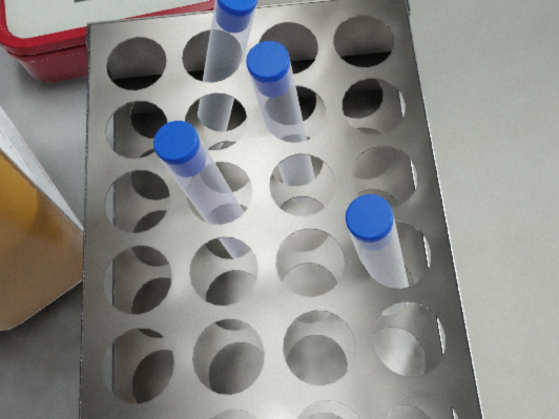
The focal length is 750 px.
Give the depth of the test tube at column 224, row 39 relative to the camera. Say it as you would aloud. Two hundred thirty-five millimetres
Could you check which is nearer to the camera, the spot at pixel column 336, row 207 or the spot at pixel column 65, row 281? The spot at pixel column 336, row 207
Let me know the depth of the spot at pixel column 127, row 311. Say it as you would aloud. Two hundred sixty-five millimetres
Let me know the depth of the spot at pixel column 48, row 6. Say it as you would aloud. Three hundred twenty-five millimetres
